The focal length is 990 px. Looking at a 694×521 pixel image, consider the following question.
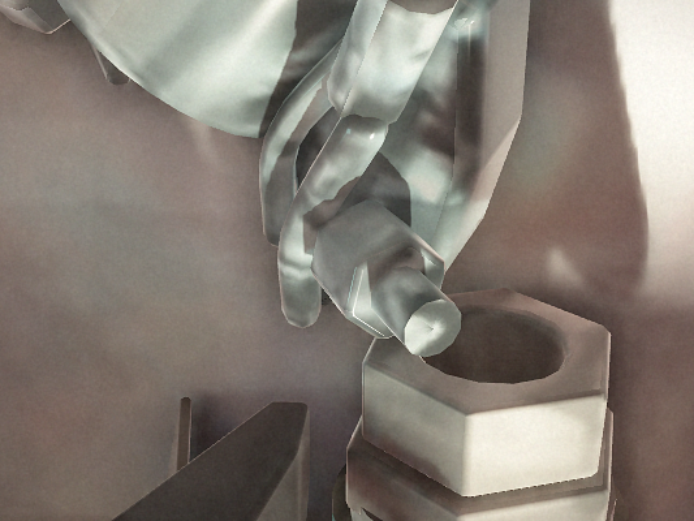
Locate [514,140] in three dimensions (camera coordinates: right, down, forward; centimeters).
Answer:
(1.9, -1.4, 11.2)

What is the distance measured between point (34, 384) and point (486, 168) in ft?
0.259

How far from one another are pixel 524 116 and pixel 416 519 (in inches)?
1.78

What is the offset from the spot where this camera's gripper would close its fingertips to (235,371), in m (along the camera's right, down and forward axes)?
(-0.033, -0.006, 0.025)

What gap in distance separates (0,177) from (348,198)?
0.171 ft

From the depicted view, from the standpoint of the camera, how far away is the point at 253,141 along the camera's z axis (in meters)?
0.118

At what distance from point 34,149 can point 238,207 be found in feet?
0.088

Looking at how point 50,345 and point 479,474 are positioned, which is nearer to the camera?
point 479,474

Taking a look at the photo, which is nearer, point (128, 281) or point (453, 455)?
point (453, 455)

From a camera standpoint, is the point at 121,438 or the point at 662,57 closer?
the point at 662,57

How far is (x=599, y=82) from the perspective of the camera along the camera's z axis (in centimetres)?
10.7

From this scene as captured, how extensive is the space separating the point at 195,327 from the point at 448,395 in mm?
46

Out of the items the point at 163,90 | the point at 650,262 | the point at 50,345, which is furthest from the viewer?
the point at 50,345

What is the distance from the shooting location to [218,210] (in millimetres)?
122

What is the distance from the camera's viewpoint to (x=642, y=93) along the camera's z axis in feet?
0.349

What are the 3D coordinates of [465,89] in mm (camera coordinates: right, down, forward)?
(10, -14, 83)

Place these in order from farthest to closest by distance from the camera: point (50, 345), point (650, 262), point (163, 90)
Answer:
point (50, 345), point (650, 262), point (163, 90)

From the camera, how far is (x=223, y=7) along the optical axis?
0.273 feet

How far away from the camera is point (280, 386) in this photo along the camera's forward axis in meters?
0.132

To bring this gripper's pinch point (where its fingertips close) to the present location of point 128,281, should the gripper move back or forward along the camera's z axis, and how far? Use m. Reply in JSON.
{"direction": "forward", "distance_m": 0.022}

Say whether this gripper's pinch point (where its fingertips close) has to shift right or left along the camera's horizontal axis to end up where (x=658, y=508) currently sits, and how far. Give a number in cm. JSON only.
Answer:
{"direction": "right", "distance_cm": 2.3}

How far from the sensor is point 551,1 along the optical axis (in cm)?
10.4

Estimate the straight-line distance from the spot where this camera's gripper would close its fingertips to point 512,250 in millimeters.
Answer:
24

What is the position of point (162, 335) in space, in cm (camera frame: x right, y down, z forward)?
(-2.5, 1.0, 13.2)

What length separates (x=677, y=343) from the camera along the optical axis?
118 mm

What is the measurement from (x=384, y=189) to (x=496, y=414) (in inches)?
0.95

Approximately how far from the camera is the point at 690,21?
102 millimetres
